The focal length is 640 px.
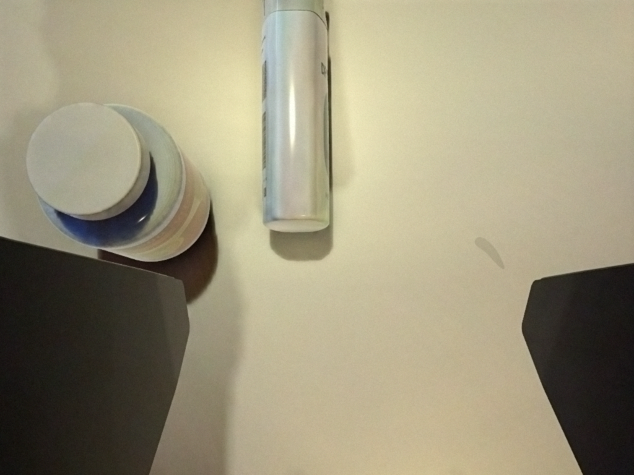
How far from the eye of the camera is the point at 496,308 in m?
0.31

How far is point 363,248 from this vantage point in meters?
0.31

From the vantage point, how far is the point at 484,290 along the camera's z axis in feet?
1.01

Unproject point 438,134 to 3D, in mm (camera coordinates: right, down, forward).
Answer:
(60, -51, 316)

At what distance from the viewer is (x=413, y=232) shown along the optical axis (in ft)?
1.02

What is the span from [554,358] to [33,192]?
27.9 centimetres

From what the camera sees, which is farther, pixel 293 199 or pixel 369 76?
pixel 369 76

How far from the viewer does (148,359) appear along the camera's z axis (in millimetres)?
90

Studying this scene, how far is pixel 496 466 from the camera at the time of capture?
0.30 metres

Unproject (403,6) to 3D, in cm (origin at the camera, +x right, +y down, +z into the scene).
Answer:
(4.4, -11.7, 32.4)

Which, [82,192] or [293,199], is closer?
[82,192]

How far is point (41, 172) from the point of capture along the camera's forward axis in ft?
0.70

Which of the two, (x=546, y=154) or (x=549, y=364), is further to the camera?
(x=546, y=154)

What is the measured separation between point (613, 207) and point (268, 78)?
17.8cm

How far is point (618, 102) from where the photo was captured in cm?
31.8

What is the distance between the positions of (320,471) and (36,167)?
7.21 inches

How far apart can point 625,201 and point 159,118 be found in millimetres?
233
